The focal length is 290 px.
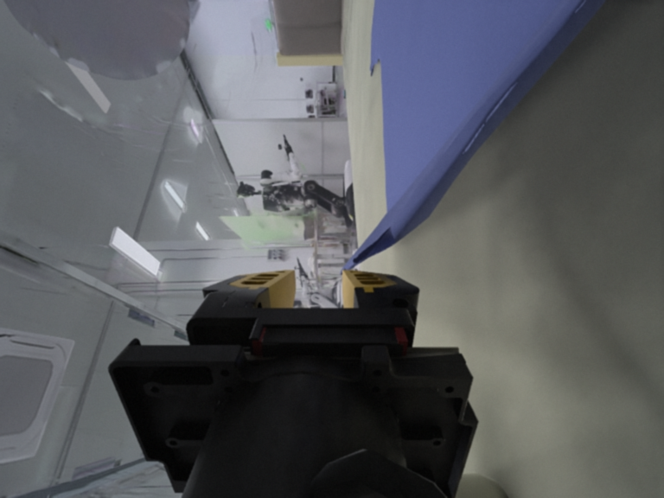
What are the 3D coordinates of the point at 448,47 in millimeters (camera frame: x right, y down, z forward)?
(104, -181, 260)

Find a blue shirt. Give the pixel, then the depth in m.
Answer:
(452, 101), 0.254 m

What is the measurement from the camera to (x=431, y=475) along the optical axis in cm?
9.8

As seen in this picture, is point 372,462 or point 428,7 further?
point 428,7

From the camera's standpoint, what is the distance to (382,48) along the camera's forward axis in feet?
1.747

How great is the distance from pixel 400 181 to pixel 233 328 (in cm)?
38.8

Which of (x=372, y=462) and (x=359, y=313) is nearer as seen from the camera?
(x=372, y=462)

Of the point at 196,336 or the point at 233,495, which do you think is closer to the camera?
the point at 233,495

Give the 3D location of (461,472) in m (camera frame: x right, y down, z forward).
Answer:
(0.042, 0.072, 0.094)

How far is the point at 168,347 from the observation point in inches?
3.13

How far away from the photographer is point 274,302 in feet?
0.411

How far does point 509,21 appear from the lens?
17.5 cm

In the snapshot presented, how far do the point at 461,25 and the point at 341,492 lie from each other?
308 mm

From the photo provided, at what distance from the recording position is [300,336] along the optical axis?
3.27 inches

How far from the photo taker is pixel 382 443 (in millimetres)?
68

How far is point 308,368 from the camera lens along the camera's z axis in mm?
77

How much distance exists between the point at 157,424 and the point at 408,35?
1.511 feet
